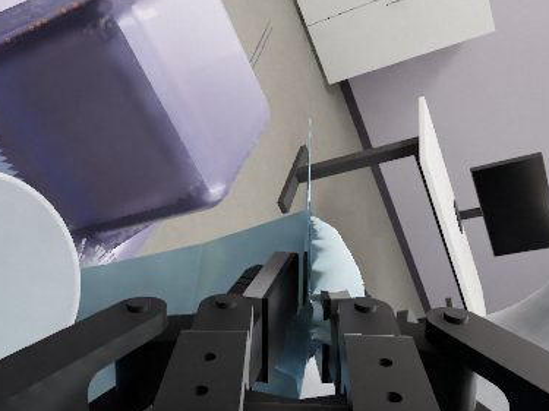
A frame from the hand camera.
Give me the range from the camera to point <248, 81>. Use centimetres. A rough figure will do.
54 centimetres.
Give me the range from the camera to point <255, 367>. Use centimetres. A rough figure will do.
12 centimetres.
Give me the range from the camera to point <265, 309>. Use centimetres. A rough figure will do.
12 centimetres.
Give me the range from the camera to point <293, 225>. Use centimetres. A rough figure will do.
19 centimetres.
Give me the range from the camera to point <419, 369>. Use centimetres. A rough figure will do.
8 centimetres.
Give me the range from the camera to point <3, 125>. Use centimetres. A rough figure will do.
45 centimetres.
